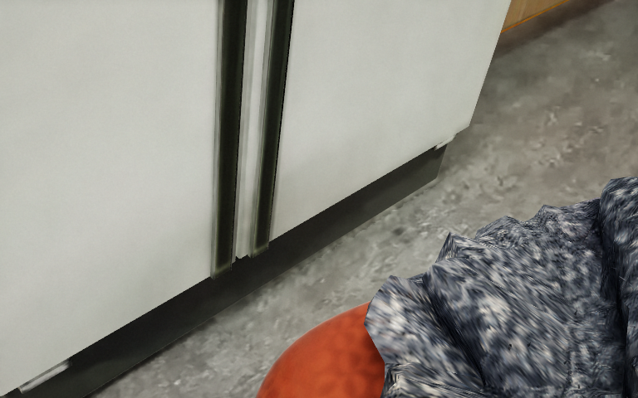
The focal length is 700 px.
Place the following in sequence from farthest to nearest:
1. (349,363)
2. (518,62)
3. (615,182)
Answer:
(518,62) → (615,182) → (349,363)

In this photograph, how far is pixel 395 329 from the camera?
0.38 m

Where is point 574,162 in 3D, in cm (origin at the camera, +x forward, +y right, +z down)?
(139.1, 50.8, -7.4)

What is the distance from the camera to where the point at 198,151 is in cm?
73.9

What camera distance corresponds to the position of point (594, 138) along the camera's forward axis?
1460 mm

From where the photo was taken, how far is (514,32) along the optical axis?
174.2 cm

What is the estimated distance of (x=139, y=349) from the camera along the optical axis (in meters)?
0.92

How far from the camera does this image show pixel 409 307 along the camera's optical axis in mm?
397

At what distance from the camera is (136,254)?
0.77m

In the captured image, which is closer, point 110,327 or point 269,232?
point 110,327

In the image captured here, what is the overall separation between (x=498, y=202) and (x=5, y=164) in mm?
909

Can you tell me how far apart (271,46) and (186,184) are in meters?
0.17

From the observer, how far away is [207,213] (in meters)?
0.81

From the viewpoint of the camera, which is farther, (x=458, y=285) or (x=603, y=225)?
(x=603, y=225)

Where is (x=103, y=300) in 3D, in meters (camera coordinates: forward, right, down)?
(0.772, -0.238, 0.112)

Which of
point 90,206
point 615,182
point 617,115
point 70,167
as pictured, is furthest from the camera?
point 617,115

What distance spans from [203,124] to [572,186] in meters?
0.86

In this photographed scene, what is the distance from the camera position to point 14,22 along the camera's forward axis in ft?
1.67

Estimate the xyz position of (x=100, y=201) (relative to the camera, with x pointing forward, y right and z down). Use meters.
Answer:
(0.679, -0.212, 0.002)

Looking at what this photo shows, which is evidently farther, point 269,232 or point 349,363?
point 269,232

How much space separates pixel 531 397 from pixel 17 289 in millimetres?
506

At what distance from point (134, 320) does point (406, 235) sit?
0.49m

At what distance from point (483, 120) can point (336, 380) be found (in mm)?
1137
